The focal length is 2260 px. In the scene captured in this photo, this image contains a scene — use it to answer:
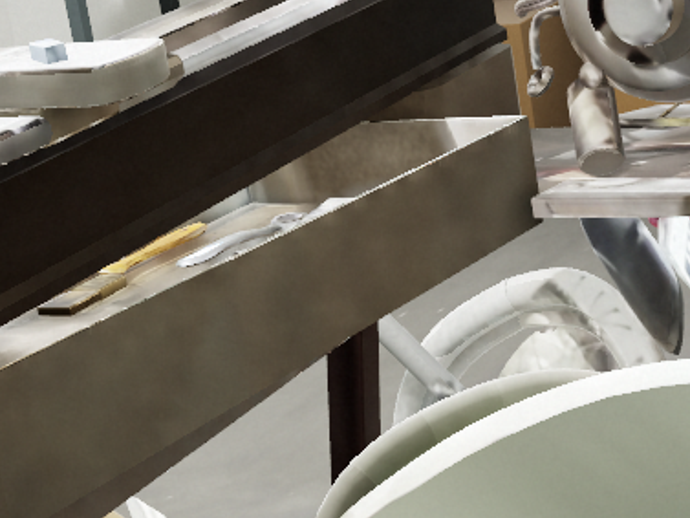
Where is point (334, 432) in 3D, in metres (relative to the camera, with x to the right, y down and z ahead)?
(-0.011, 0.175, 2.276)

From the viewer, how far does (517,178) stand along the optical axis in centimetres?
182.1

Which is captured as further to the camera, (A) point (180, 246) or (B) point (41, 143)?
(A) point (180, 246)

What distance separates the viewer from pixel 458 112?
76.97 inches

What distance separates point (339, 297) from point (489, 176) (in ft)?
0.706

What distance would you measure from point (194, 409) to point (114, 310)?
27.4cm

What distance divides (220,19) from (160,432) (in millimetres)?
478

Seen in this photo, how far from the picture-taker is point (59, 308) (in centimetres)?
176.5

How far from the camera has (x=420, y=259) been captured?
1715 millimetres

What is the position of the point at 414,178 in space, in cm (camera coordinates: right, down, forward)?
(5.2, -6.1, 170.5)

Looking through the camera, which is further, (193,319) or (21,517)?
(193,319)

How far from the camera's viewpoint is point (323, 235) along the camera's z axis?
5.303 feet

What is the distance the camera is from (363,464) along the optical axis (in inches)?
39.72

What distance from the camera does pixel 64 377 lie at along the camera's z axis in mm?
1410

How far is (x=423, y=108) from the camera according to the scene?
6.320ft

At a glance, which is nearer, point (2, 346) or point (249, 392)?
point (249, 392)

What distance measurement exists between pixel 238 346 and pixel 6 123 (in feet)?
0.762
